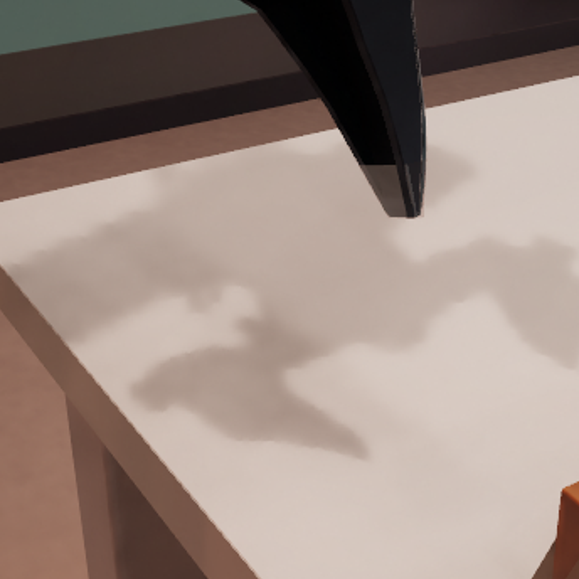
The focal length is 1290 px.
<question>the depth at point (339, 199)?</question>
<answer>Around 55 cm.</answer>
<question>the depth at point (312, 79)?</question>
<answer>Around 31 cm.</answer>
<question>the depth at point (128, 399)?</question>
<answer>Around 41 cm.</answer>
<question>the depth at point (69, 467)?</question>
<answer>Around 170 cm.</answer>
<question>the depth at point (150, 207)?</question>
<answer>Around 55 cm.</answer>
